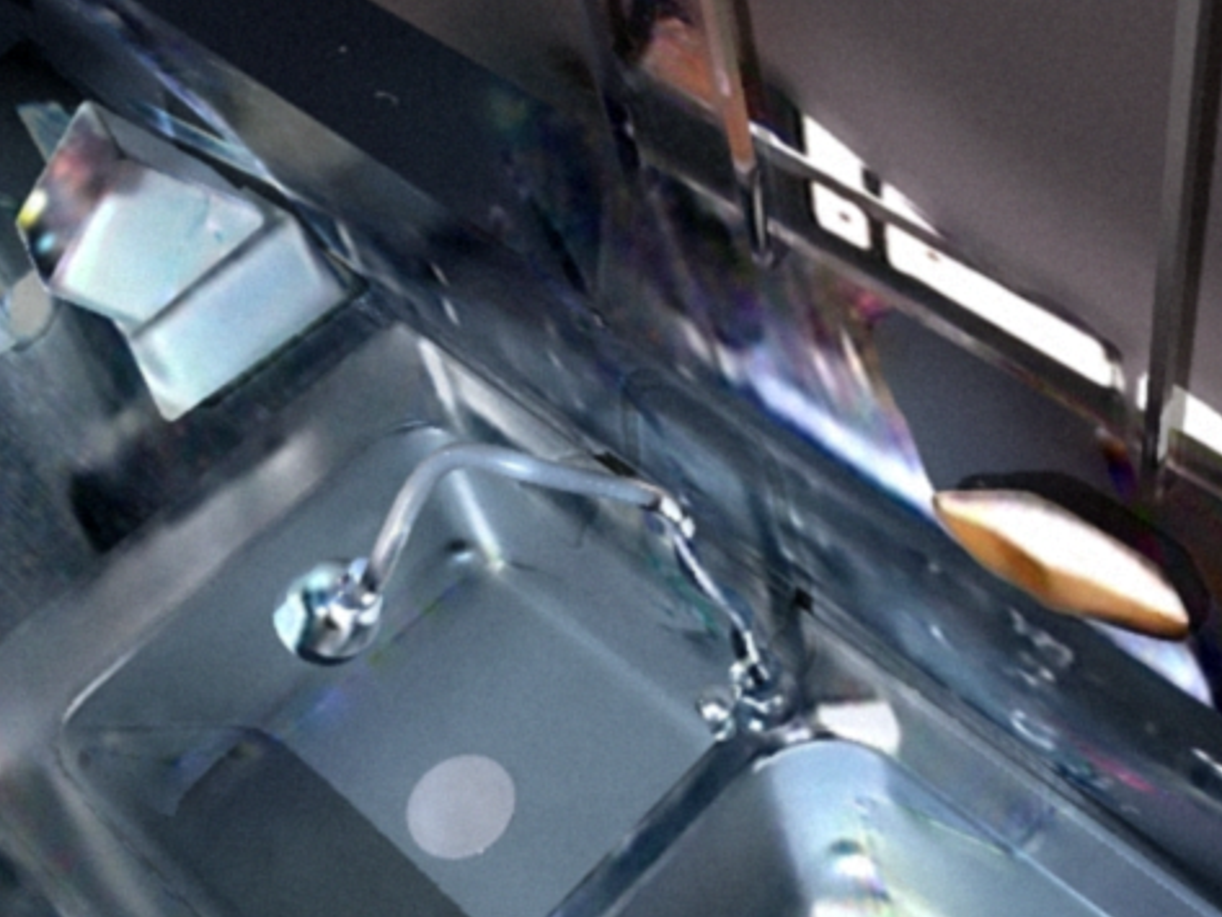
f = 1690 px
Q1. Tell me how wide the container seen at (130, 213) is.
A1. 14 cm.

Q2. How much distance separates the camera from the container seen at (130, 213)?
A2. 124 cm.

